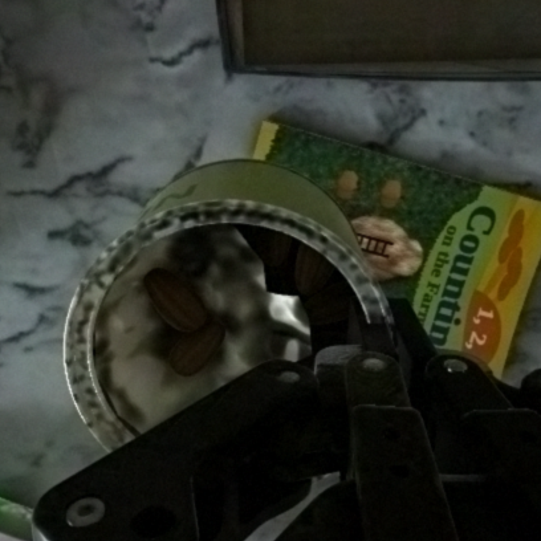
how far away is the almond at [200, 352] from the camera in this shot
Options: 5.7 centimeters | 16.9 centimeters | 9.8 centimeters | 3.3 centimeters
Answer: 16.9 centimeters
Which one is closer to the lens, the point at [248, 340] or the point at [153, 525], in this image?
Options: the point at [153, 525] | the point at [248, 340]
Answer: the point at [153, 525]
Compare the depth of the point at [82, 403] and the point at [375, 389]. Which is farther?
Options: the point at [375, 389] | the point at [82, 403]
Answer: the point at [82, 403]
